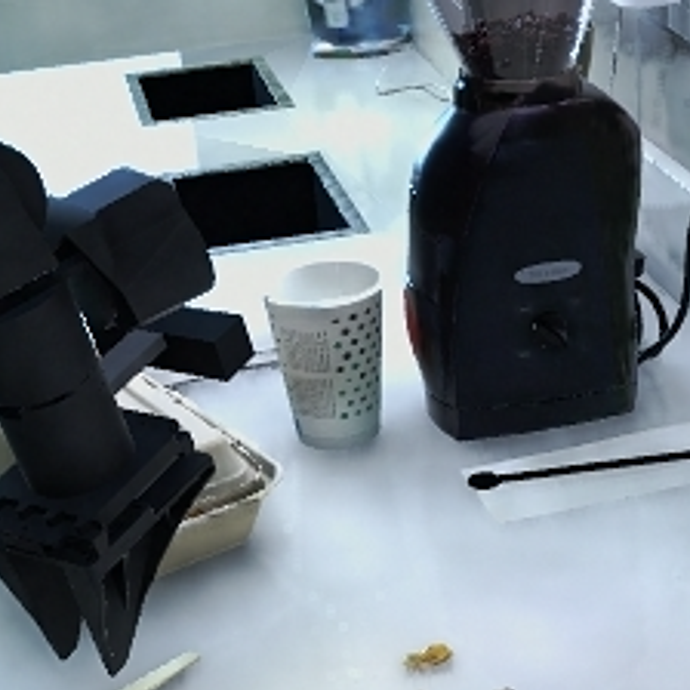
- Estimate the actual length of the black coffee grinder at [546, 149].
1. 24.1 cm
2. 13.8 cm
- 1.
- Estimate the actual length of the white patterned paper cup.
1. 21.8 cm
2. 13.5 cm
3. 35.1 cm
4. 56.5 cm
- 2.
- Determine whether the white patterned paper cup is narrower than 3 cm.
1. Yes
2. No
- 2.
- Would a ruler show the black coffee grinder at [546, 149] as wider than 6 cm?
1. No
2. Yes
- 2.
